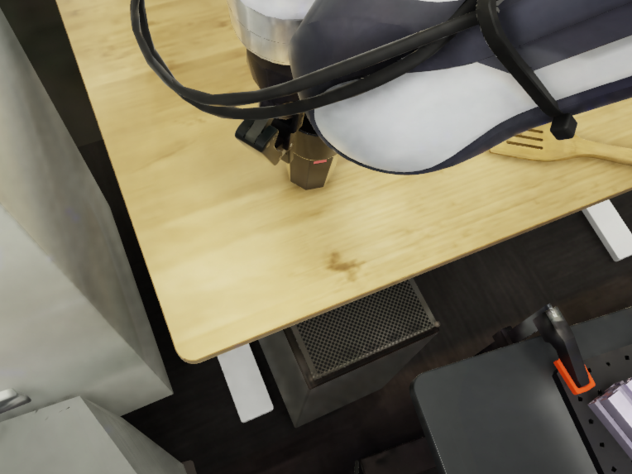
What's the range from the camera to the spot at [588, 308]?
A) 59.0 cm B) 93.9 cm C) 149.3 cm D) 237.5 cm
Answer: C)
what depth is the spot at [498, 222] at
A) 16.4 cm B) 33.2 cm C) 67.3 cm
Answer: C)
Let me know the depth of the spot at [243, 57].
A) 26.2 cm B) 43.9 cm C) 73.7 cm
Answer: C)
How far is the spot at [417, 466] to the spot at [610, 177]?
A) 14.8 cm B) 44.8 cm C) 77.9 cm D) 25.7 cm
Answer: C)
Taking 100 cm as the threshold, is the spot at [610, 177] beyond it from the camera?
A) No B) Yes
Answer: A)
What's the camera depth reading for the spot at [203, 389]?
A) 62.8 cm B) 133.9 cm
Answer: B)
